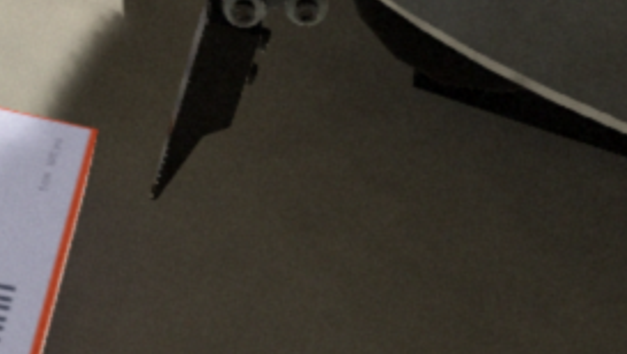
### Is the surface at column 513, row 19 in excess of 50cm from the lens?
No.

### Camera-to-surface at column 449, row 74 range in centimeters?
Roughly 42.8cm.

### Find out if the surface at column 10, row 191 is farther than 12cm from the camera
Yes.

### the surface at column 380, row 14 vs the surface at column 520, row 3, which is further away
The surface at column 380, row 14.

